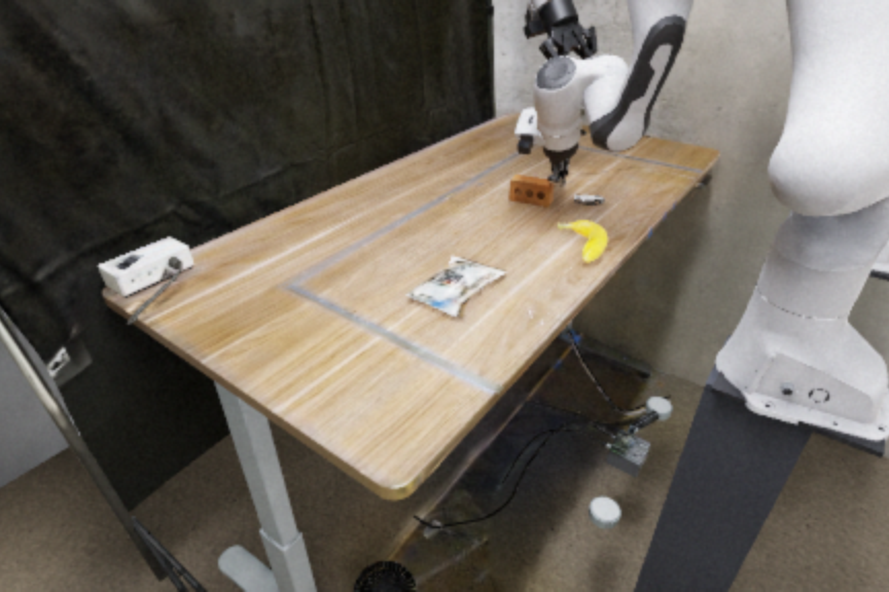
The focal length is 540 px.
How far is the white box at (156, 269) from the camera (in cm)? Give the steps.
Real span ≈ 14.2 cm
Opposite edges: (117, 292), (188, 251)
Apparent span = sqrt((188 - 117)^2 + (292 - 251)^2) = 82 px
Depth = focal length * real span / apparent span = 540 * 14.2 / 82 = 93.5 cm
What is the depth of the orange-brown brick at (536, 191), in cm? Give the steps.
Real span ≈ 10.2 cm
Opposite edges: (510, 187), (553, 194)
Apparent span = sqrt((553 - 510)^2 + (194 - 187)^2) = 44 px
Depth = focal length * real span / apparent span = 540 * 10.2 / 44 = 125.2 cm
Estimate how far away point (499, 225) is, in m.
1.214
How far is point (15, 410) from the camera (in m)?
1.636
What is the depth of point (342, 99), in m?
1.343
